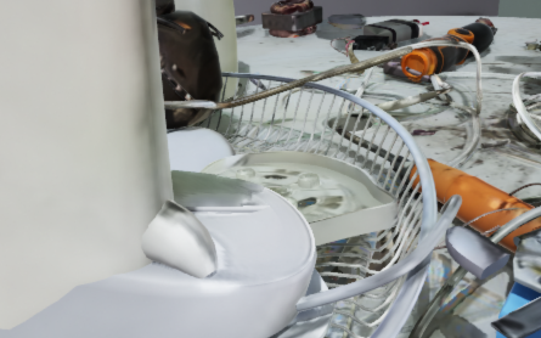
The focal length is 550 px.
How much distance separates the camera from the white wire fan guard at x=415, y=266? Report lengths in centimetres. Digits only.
22.0
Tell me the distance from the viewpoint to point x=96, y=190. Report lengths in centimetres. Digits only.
17.7
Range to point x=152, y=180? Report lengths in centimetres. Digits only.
18.4
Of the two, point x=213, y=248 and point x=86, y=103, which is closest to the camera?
point x=86, y=103
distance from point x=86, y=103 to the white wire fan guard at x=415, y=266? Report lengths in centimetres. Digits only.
13.8
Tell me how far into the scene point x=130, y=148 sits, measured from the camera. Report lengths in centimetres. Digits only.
17.4
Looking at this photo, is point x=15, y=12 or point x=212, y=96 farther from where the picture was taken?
point x=212, y=96
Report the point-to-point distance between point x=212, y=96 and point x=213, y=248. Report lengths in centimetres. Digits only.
30.0
